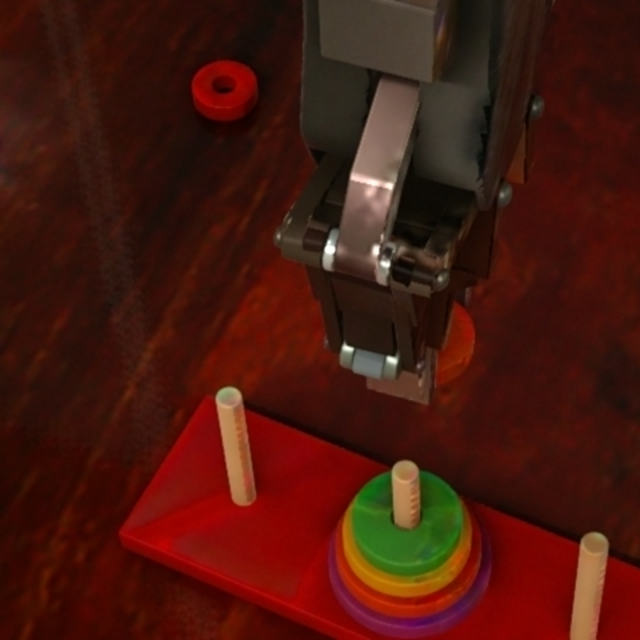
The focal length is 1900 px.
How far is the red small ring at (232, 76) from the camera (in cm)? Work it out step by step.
Physical span ≈ 2.5 cm
Edges: (192, 91), (257, 91)
Span in pixels = 257 - 192 = 65 px
Distance from the camera = focal length × physical span / span in pixels = 1900 × 2.5 / 65 = 73.1 cm
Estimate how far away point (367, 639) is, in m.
0.594
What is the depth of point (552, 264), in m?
0.693
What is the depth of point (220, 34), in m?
0.759
